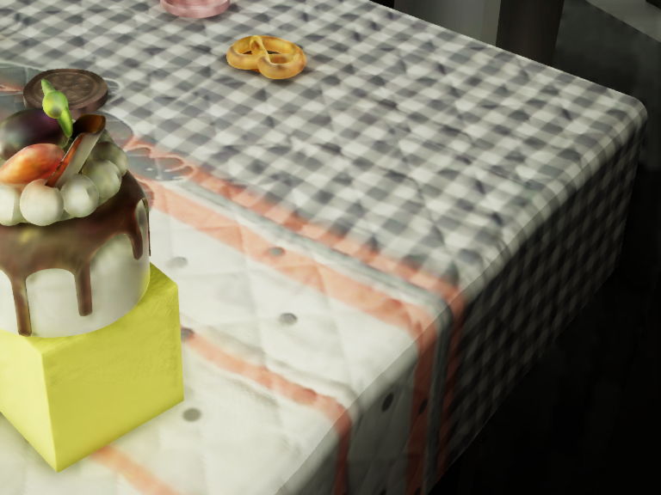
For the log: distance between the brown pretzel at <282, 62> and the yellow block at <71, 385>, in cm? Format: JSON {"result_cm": 31.6}
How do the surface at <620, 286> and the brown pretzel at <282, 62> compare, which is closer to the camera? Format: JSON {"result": "brown pretzel at <282, 62>"}
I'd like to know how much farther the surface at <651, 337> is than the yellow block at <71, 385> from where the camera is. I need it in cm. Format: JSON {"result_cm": 46.3}
